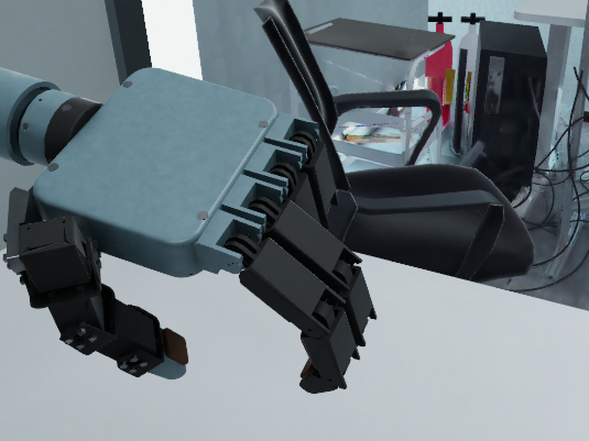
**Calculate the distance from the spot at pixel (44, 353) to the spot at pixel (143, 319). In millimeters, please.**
About 530 mm

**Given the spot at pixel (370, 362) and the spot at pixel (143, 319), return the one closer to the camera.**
The spot at pixel (143, 319)

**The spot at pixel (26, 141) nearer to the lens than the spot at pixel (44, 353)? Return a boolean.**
True

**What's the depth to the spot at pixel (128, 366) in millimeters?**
About 397 mm

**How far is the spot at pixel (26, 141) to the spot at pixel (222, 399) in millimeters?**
About 472 mm

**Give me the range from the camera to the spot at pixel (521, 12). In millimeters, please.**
About 2107 mm

